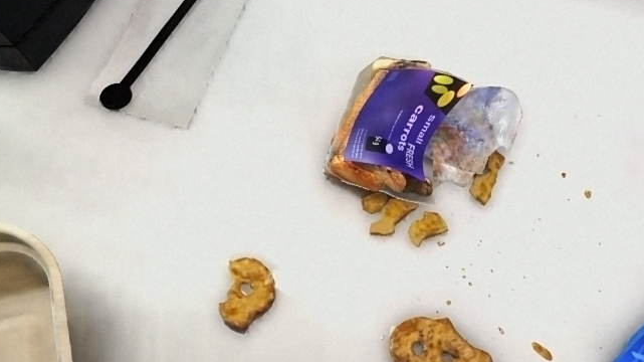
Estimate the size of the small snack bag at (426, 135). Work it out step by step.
Actual span ≈ 10.0 cm
Endpoints: (344, 108), (488, 156)
Apparent span = √((488 − 344)² + (156 − 108)²) = 152 px
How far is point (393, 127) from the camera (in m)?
0.210
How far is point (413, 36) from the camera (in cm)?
28.4
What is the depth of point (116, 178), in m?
0.249
